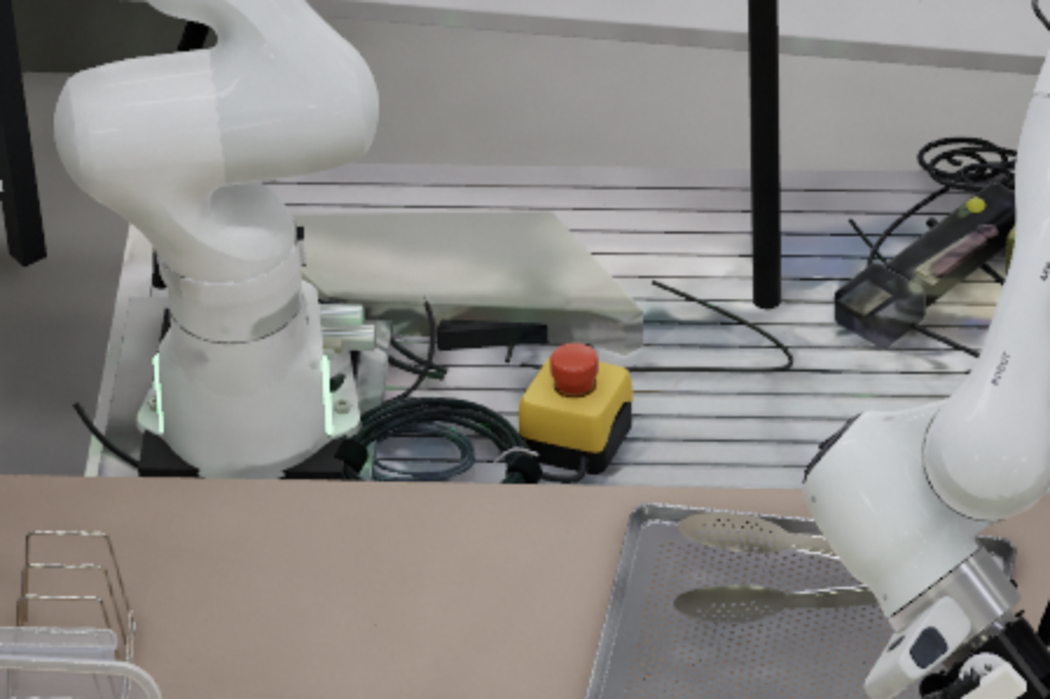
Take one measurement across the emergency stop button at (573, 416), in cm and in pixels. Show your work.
Real size ≈ 10.0 cm
Edge pixels: (544, 465), (606, 362)
Size in the image = √((606 − 544)² + (465 − 362)²) = 120 px
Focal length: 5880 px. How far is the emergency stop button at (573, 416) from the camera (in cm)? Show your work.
Depth = focal length × real size / size in the image = 5880 × 10.0 / 120 = 490.0 cm
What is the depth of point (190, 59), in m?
4.672
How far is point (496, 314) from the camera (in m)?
5.025
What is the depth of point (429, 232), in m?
5.089
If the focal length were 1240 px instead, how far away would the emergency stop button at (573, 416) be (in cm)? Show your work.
Depth = focal length × real size / size in the image = 1240 × 10.0 / 120 = 103.3 cm
